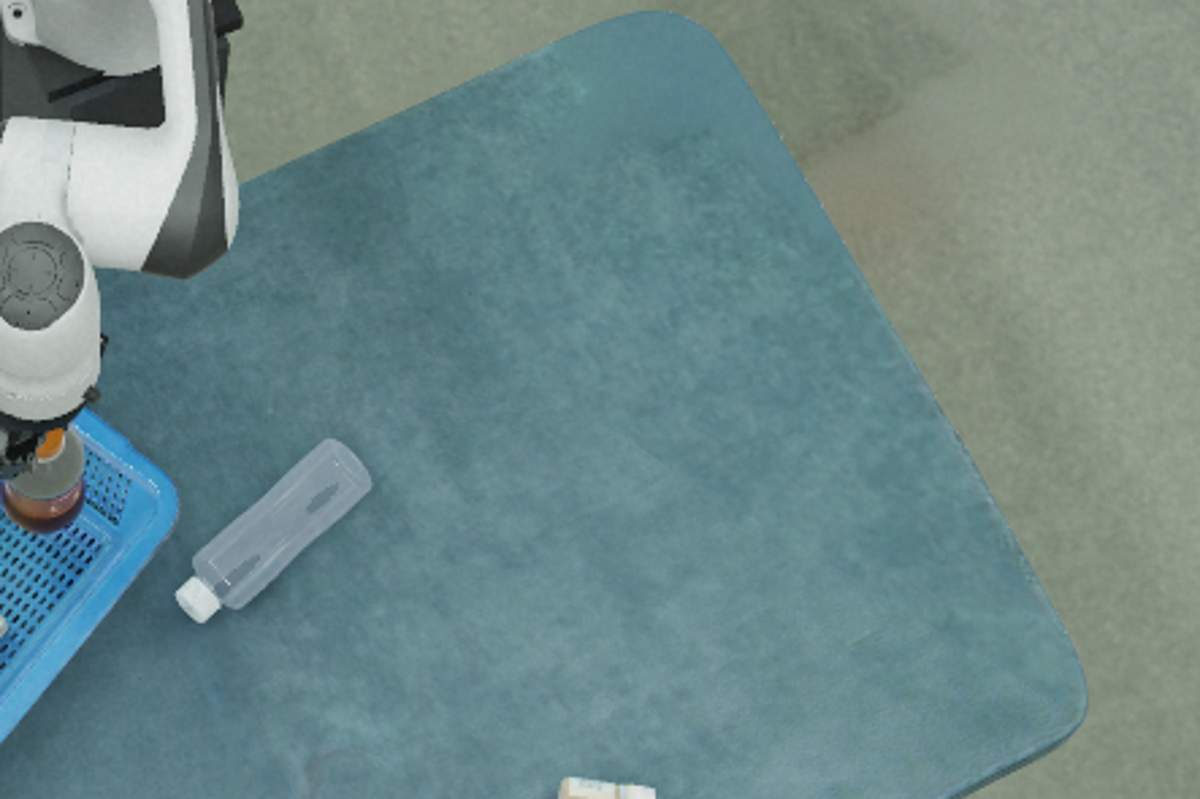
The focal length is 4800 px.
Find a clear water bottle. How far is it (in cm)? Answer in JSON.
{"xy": [302, 510], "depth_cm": 370.2}
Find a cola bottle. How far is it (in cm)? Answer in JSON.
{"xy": [66, 494], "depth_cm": 352.3}
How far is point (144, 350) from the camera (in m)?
3.783
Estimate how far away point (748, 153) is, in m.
3.885
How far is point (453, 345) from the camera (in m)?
3.810
